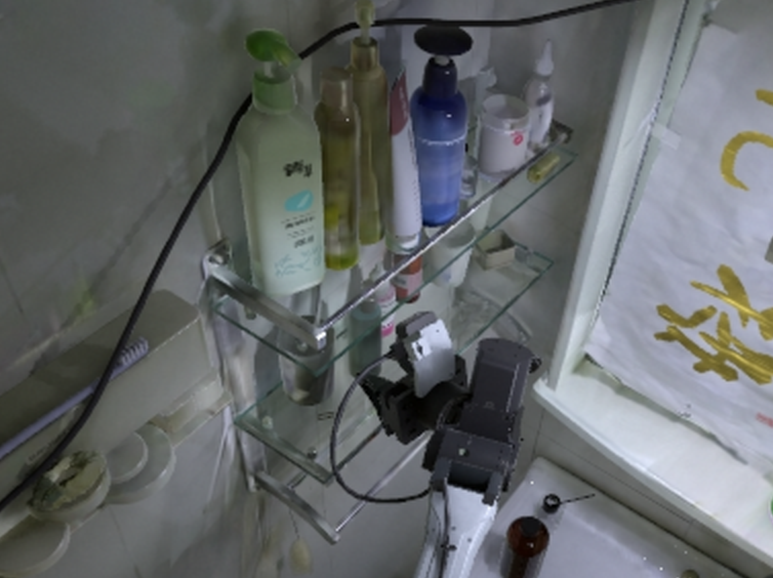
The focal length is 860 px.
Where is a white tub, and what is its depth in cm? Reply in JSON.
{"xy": [499, 164], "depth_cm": 101.0}
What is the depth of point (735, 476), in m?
1.199
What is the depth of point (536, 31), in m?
1.024
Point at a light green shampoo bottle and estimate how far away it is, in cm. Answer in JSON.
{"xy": [290, 222], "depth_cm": 79.7}
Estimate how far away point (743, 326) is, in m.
1.093
